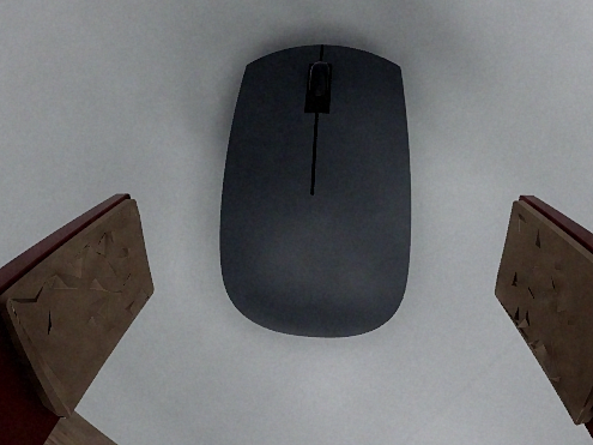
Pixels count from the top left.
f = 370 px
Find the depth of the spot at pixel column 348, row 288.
Looking through the camera, the spot at pixel column 348, row 288 is about 4.4 inches away.
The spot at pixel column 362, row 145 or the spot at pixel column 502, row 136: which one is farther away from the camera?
When the spot at pixel column 362, row 145 and the spot at pixel column 502, row 136 are compared by camera distance, the farther is the spot at pixel column 502, row 136.
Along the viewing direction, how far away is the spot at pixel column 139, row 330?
The distance from the camera to the spot at pixel column 139, row 330 is 5.9 inches.
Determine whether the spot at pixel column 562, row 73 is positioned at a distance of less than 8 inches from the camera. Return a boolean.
True
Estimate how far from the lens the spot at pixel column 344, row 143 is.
In this image, the depth of the spot at pixel column 344, row 143 is roughly 4.2 inches.
